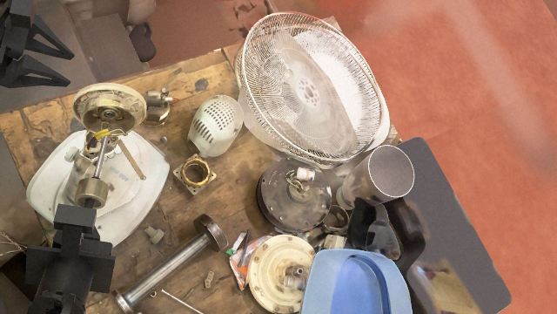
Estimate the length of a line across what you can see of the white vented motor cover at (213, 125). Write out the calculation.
True span ~ 10.2 cm
Opposite edges: (195, 114), (234, 138)
Span in the image = sqrt((234 - 195)**2 + (138 - 114)**2) = 46 px
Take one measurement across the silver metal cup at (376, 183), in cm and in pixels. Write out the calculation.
True span ~ 11.0 cm
Opposite edges: (358, 164), (391, 200)
Span in the image = sqrt((391 - 358)**2 + (200 - 164)**2) = 49 px
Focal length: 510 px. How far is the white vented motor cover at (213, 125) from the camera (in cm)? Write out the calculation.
Depth = focal length * true span / span in the image = 510 * 10.2 / 46 = 113.1 cm
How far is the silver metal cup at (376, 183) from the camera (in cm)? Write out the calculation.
Depth = focal length * true span / span in the image = 510 * 11.0 / 49 = 114.5 cm
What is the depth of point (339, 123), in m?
1.277
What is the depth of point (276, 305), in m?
1.081
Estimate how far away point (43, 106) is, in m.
1.103
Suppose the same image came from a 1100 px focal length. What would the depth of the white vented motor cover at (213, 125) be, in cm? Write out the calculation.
Depth = focal length * true span / span in the image = 1100 * 10.2 / 46 = 243.9 cm
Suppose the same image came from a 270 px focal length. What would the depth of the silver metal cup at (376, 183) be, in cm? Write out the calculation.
Depth = focal length * true span / span in the image = 270 * 11.0 / 49 = 60.6 cm
